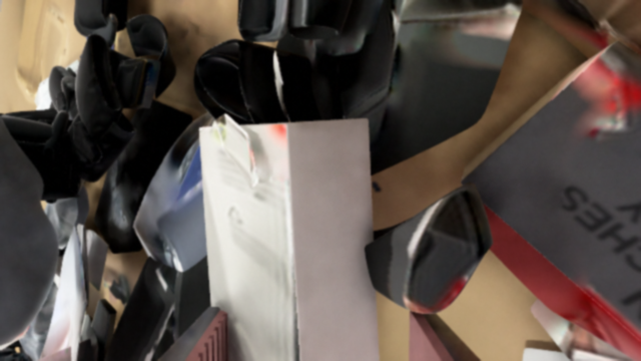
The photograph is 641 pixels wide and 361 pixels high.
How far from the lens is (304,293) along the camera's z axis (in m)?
0.079

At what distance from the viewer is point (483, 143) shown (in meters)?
0.142

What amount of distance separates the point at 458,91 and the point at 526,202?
4.2 cm

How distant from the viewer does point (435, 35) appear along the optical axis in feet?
0.352

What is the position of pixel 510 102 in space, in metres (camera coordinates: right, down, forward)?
(0.081, -0.033, 0.136)

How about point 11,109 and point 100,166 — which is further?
point 11,109

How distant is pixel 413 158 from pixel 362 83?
50mm

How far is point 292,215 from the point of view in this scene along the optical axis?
0.077 metres

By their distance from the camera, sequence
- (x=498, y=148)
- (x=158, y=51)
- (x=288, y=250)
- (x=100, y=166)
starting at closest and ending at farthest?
(x=288, y=250) < (x=498, y=148) < (x=100, y=166) < (x=158, y=51)

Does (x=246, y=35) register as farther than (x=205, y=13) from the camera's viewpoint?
No

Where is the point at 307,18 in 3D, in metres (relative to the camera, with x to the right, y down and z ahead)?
(-0.005, -0.059, 0.115)

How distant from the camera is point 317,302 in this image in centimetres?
8.3

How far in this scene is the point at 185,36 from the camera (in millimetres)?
222

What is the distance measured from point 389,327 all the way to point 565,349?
0.262 feet

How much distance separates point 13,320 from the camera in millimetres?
117

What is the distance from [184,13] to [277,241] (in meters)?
0.209

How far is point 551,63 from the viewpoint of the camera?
0.128 meters
